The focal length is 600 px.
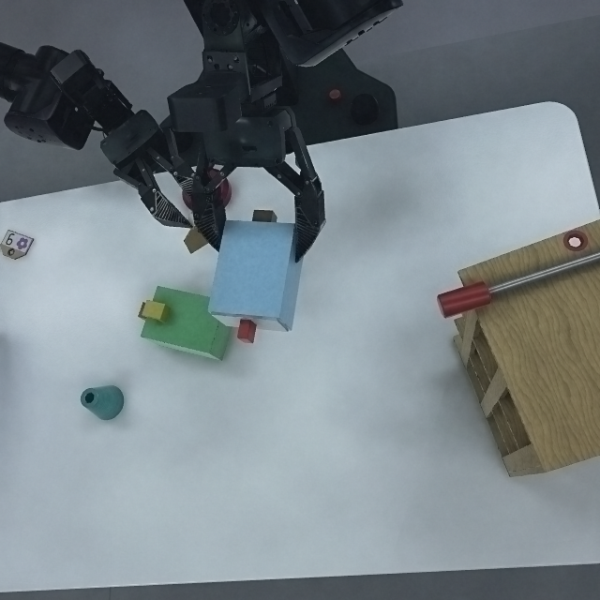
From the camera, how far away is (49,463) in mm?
854

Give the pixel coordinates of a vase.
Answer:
(107, 397)

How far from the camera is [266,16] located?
0.511 meters

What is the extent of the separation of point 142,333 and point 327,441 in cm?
28.8

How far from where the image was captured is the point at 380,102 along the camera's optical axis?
56.85 inches

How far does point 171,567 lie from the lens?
775mm

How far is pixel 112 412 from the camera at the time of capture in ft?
2.765

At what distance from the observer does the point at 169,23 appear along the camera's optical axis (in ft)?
6.810

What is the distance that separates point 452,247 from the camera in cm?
81.7

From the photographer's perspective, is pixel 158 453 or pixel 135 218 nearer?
pixel 158 453

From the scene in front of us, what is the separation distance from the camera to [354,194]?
2.860ft

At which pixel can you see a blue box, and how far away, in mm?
(270, 273), 627 mm

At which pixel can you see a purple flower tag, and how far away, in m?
[21, 242], 0.973 m

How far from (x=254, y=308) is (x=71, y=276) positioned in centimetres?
44.5

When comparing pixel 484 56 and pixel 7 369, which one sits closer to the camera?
pixel 7 369

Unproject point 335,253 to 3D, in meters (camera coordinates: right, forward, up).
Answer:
(0.050, 0.852, 0.066)

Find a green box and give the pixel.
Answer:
(182, 322)

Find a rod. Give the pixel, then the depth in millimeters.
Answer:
[476,291], 509 millimeters

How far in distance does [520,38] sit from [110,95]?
1424 millimetres

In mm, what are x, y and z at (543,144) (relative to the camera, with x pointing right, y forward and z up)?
(335, 831, 214)

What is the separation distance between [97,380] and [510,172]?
65.5 cm

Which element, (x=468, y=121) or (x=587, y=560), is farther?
(x=468, y=121)
